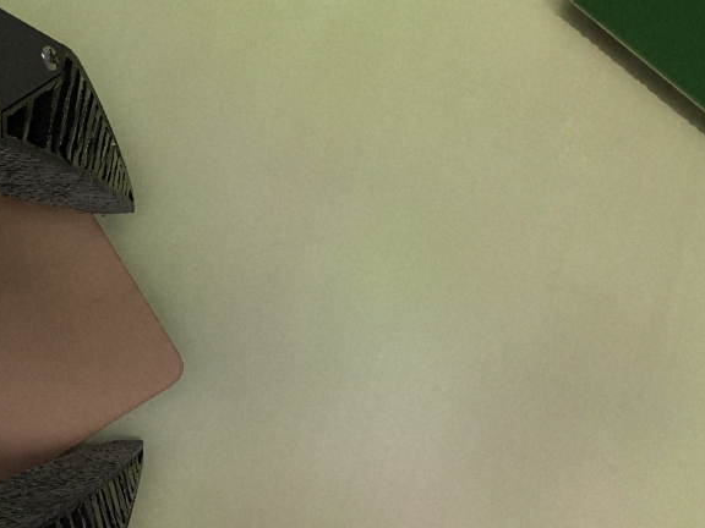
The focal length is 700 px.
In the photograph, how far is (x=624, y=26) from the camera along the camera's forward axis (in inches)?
8.78

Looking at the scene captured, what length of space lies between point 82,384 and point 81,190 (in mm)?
56

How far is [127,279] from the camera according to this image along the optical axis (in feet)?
0.633

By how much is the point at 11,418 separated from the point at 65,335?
24mm

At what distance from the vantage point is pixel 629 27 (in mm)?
222

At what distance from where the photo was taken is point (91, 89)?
161 mm

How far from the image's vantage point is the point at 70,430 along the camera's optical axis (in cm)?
18.8

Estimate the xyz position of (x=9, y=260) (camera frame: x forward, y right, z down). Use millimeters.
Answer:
(185, -89, -1)

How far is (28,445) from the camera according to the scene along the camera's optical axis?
185 millimetres

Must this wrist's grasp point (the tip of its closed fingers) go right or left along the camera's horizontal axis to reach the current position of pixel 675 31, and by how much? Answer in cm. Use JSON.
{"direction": "right", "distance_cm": 16.1}

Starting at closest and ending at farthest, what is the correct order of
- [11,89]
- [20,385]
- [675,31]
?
[11,89], [20,385], [675,31]

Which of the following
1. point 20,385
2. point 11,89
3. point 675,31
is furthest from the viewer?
point 675,31

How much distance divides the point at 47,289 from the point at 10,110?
0.070m

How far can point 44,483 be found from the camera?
0.153 metres

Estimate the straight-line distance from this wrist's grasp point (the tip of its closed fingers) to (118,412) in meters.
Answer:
0.024

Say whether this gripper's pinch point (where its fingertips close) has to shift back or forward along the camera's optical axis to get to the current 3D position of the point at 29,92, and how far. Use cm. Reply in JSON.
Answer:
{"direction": "back", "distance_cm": 6.3}

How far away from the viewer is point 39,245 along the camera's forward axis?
0.615ft

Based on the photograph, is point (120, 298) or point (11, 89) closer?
point (11, 89)

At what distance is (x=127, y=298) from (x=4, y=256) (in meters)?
0.032

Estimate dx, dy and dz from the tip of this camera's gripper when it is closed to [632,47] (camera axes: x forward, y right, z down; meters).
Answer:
(0.031, 0.154, -0.090)

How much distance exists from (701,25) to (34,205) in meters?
0.196

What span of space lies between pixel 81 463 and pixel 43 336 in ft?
0.124

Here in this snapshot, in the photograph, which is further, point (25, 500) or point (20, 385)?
point (20, 385)

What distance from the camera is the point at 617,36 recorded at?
0.752 feet

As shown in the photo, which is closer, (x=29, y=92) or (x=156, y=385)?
(x=29, y=92)

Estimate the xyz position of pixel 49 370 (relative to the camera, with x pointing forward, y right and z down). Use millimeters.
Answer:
(187, -79, 28)

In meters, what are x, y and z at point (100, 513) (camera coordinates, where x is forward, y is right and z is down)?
(0.153, -0.054, 0.054)
